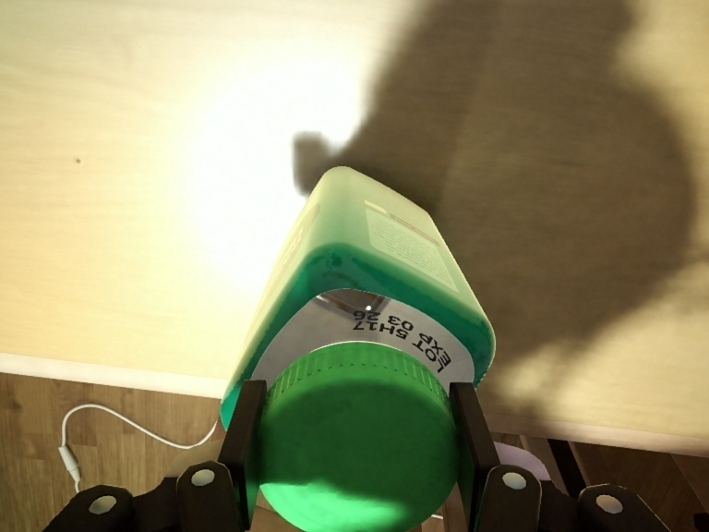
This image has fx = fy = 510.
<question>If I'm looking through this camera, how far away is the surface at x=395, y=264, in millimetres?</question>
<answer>169 millimetres or so.</answer>
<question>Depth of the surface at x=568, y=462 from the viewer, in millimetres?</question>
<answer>It's about 848 millimetres away.</answer>
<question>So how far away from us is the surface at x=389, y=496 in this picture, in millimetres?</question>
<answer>The depth is 146 millimetres.</answer>
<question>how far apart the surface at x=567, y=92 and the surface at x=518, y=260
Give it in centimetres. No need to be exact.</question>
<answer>About 10 centimetres, straight-line.</answer>
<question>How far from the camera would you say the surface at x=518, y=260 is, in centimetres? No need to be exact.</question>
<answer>About 33 centimetres.</answer>
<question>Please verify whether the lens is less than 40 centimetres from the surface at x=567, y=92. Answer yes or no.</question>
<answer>Yes.</answer>
